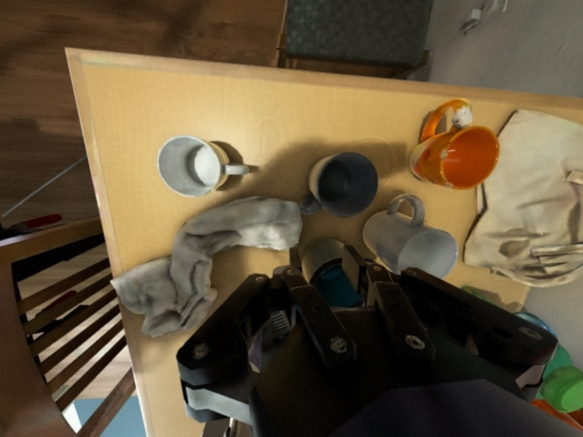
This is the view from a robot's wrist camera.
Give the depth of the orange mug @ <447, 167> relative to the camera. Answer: 350 millimeters
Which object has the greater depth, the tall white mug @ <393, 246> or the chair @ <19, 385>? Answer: The chair
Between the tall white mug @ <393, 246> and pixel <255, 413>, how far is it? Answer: 276 millimeters
